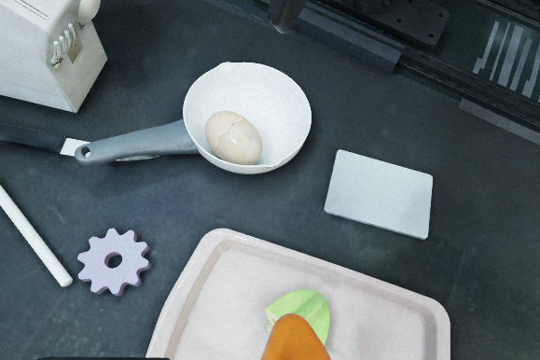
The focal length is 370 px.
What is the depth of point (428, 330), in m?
0.306
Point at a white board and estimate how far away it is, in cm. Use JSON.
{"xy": [368, 200], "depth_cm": 34.9}
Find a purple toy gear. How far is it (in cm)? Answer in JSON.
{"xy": [96, 274], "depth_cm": 28.5}
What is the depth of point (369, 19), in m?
0.419
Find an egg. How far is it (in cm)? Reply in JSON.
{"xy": [244, 151], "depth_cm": 31.5}
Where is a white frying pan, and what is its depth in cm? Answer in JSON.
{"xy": [276, 91], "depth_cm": 38.0}
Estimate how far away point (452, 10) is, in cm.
49.0
